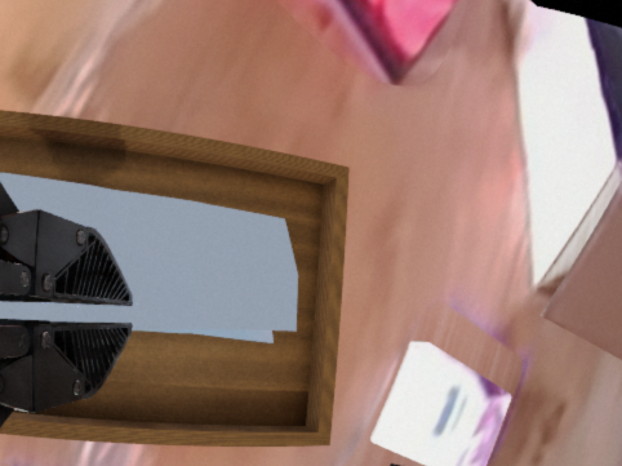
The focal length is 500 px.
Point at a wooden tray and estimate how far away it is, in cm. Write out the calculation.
Location: (323, 314)
Endpoints: (318, 432), (337, 178)
Size in pixels = √((337 - 318)² + (432 - 178)²) = 255 px
Actual size ≈ 14.4 cm
Distance = focal length × actual size / size in pixels = 500 × 14.4 / 255 = 28.2 cm
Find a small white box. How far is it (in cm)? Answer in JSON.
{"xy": [430, 415], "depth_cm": 30.9}
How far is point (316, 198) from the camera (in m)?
0.296
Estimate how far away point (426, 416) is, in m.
0.308
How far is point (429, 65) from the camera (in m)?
0.340
